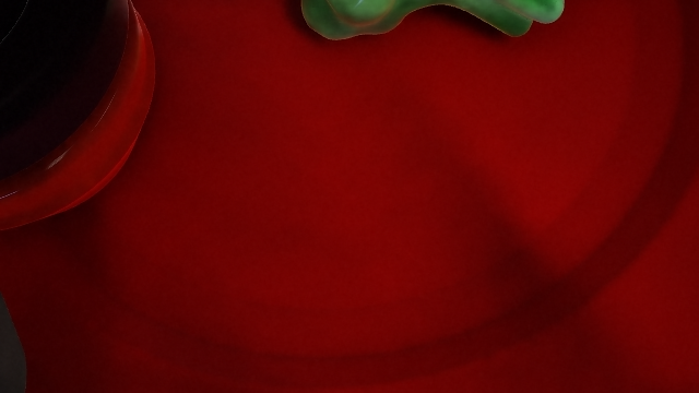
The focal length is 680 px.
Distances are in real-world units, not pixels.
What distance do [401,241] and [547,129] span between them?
0.139 ft

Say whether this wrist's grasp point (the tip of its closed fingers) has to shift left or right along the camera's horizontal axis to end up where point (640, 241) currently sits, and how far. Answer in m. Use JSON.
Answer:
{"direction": "right", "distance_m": 0.055}

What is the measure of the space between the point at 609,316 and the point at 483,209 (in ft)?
0.111

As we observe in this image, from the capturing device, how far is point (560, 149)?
0.151 metres

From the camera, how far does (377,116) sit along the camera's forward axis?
157 mm

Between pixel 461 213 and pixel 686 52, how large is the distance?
0.211 ft

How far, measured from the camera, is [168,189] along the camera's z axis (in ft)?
0.505

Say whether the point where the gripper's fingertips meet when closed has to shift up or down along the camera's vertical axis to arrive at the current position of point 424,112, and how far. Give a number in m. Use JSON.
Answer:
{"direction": "up", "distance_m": 0.024}

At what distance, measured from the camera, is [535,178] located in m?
0.149

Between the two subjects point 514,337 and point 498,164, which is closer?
point 514,337

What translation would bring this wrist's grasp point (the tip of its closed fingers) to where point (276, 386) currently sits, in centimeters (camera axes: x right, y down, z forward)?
(-1.7, 3.1, 5.3)

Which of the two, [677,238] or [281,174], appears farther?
[281,174]

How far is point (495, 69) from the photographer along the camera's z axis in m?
0.160

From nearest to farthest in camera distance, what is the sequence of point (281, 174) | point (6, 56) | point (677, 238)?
point (6, 56), point (677, 238), point (281, 174)

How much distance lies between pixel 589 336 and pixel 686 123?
0.177ft

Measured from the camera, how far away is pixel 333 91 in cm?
16.1

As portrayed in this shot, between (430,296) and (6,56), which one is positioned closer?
(6,56)

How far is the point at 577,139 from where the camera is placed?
15.2 centimetres

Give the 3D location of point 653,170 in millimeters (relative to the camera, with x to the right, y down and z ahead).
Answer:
(65, -5, 145)

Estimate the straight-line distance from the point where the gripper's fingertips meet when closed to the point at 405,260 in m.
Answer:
0.069

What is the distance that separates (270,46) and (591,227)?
0.086 metres

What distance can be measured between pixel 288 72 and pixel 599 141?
0.073m

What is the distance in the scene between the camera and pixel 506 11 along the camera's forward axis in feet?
0.481

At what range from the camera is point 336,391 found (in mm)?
127

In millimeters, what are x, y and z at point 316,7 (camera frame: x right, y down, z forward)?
(-7, -40, 145)

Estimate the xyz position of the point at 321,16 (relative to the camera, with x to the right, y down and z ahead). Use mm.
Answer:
(-6, -38, 145)

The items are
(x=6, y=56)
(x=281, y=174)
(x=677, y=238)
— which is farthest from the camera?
(x=281, y=174)
